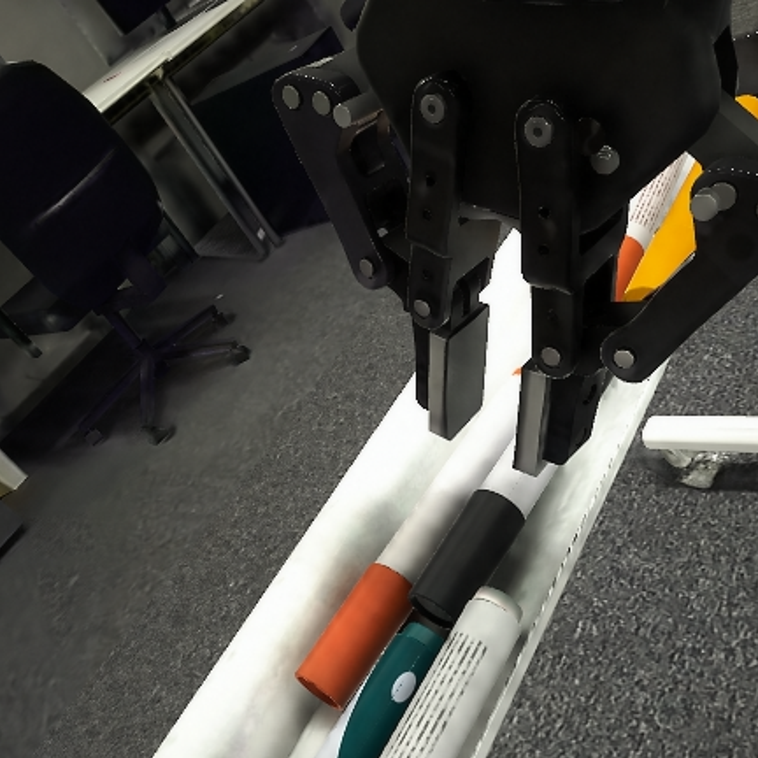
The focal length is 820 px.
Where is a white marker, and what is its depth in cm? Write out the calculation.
Pixel: (478, 665)
Endpoints: (407, 710), (463, 742)
Size in pixels = √((463 - 407)² + (742 - 710)²) = 64 px
True size ≈ 1.6 cm
Depth = focal length × true size / size in pixels = 820 × 1.6 / 64 = 20.5 cm
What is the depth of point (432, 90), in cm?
17.2
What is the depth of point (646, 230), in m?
0.34
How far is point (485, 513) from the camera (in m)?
0.25
